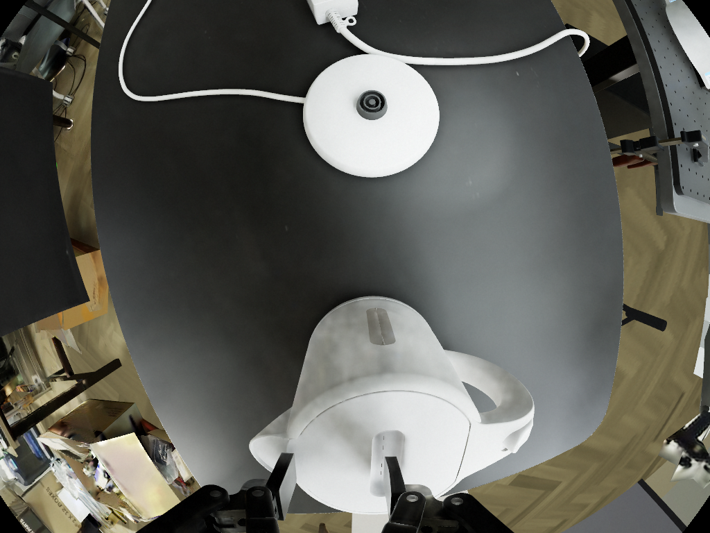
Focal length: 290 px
Q: How much distance separates the camera from the kettle power cable @ (297,98)? Use millimeters.
A: 256 mm
Q: Give me the direct distance from the kettle power cable @ (297,98) to the spot at pixel (435,279). Use millimeters.
A: 232 mm
Q: Farther one, the spot at pixel (173,5) or the white electric kettle @ (391,396)?
A: The spot at pixel (173,5)
Q: In this image, which is closer: the spot at pixel (191,51) or the spot at pixel (414,488)?
A: The spot at pixel (414,488)
Q: I'd like the distance from the camera to the extension cord cable @ (424,62). Use millimeters.
A: 247 mm
Q: Of the two, the spot at pixel (362,348) and the spot at pixel (105,87), which one is farther back?
A: The spot at pixel (105,87)
